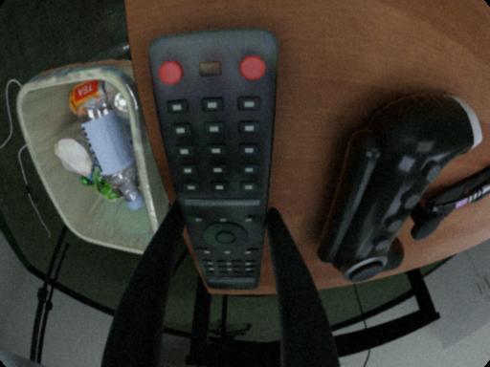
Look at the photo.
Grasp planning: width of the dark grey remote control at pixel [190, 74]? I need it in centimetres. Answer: 4.3 cm
